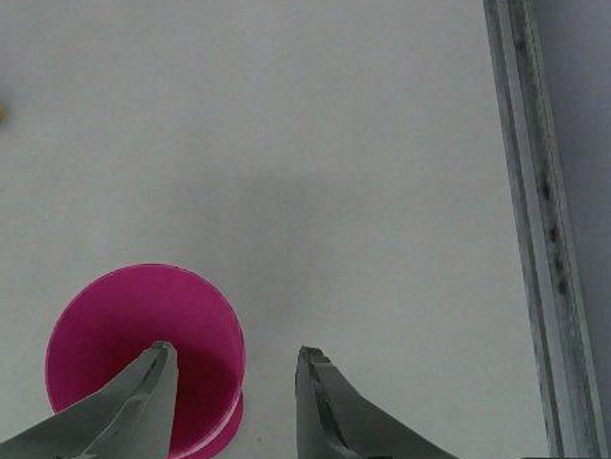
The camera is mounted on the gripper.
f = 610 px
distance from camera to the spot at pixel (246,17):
530mm.
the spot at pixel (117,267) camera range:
436mm.
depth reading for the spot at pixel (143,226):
449mm.
